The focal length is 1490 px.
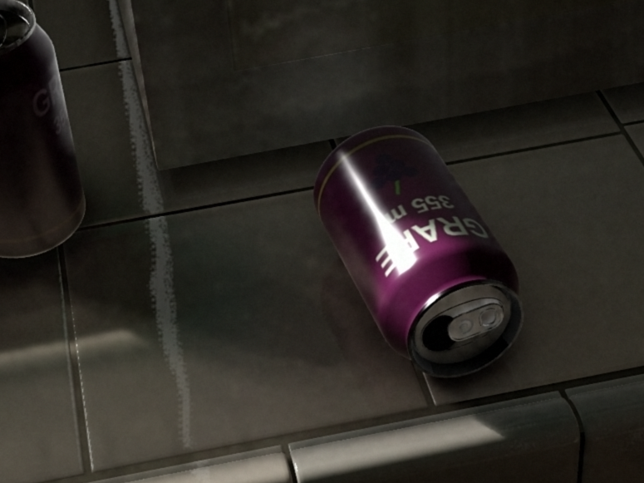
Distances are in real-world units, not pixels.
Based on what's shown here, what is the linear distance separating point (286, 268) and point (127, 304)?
3.17 inches

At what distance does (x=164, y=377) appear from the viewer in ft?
2.244

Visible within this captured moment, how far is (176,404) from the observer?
2.199 feet

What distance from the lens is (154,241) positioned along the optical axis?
76.0cm

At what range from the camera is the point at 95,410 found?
0.670 m

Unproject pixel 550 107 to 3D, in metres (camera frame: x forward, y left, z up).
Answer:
(0.830, -0.127, 0.074)

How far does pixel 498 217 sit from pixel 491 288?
121mm

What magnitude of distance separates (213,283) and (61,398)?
0.100 m

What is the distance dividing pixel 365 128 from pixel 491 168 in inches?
2.76

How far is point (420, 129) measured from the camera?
82.1 cm

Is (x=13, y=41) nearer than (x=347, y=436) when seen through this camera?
No

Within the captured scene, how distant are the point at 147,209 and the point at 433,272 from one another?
7.98 inches

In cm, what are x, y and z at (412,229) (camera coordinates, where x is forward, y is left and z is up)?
(65.4, -4.0, 0.5)

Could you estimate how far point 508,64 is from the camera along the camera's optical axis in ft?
2.570

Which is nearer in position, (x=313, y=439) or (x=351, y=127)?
(x=313, y=439)

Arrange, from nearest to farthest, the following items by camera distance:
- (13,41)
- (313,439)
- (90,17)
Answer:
(313,439)
(13,41)
(90,17)

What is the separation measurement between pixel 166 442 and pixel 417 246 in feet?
0.459

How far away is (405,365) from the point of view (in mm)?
681

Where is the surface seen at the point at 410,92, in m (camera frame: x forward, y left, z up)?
(0.781, -0.047, 0.078)

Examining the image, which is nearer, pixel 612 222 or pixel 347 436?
pixel 347 436

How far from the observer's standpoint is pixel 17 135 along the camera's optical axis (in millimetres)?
703

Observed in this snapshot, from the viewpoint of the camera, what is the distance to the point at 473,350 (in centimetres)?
66.4

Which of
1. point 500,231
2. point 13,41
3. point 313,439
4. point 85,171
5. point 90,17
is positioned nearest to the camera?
point 313,439
